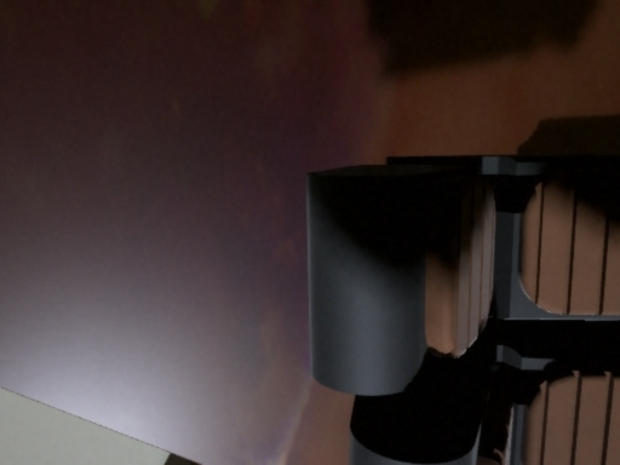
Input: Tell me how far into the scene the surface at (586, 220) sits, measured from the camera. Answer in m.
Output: 0.06 m
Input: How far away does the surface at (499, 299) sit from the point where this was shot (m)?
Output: 0.07 m
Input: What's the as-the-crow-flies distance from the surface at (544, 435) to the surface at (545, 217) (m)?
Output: 0.03 m
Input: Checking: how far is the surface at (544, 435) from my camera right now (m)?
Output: 0.06 m
